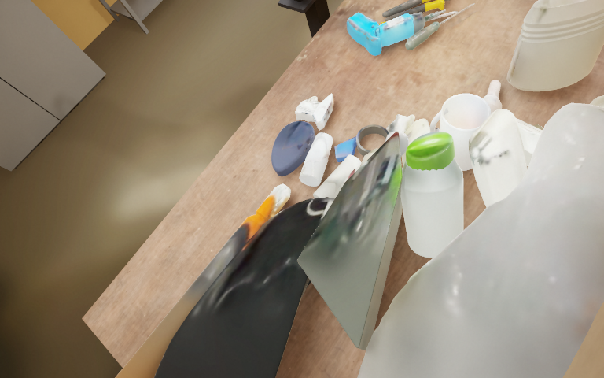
i need the depth for the white irregular block at 314,113
[inches] Answer in JSON.

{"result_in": 33.4}

Depth-wise, which is further back, the translucent container at 434,209 or the blue cordless drill at 375,34? Answer in JSON.

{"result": "blue cordless drill"}

Q: distance between the white irregular block at 314,113 and the blue cordless drill at 375,34 (inches)? Answer in JSON.

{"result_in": 10.2}

Of the spot at pixel 543,11 and the spot at pixel 521,225, which sits deeper in the scene? Answer in JSON.

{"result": "spot at pixel 543,11"}

